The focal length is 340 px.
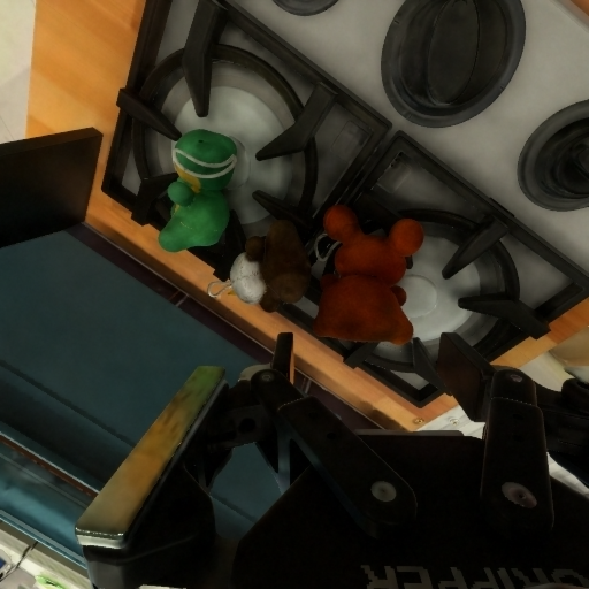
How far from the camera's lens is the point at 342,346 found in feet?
0.814

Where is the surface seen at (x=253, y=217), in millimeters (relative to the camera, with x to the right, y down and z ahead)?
(-27, -50, 221)

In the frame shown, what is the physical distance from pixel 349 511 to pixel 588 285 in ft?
0.631

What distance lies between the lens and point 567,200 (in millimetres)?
173

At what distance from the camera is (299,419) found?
3.44 inches

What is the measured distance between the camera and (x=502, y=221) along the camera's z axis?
6.98 inches

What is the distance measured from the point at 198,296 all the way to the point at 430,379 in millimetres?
193

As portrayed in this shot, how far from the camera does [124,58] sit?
0.693 ft

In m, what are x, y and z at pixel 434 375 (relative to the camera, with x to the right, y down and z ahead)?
(0.093, 0.054, 0.226)

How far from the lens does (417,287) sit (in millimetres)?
209

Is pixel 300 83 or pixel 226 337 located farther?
pixel 226 337

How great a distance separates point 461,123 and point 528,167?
0.040 m

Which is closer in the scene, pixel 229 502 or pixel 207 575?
pixel 207 575

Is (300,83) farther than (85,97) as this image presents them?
No

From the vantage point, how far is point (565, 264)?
0.180 metres

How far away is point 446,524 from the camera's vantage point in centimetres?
6.6

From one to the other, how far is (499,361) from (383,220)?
14.8cm
